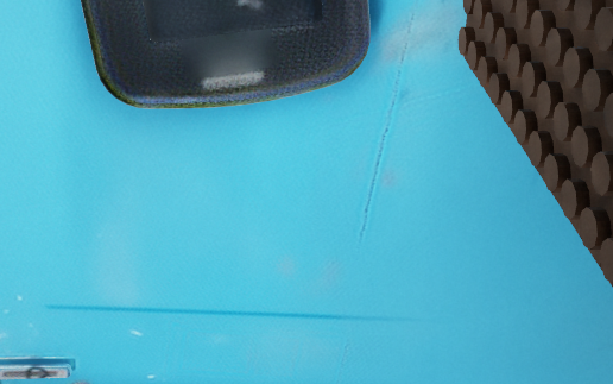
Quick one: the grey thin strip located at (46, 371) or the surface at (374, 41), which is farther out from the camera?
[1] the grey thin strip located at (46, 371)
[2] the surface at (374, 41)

[1]

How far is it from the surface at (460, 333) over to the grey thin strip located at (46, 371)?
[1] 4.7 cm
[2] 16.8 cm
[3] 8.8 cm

[3]

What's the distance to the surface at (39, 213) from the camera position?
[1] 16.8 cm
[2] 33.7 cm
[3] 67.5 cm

[1]

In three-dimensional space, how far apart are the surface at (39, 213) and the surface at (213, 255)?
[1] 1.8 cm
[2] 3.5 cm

[2]

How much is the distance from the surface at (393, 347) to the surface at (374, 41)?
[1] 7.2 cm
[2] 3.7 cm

[1]

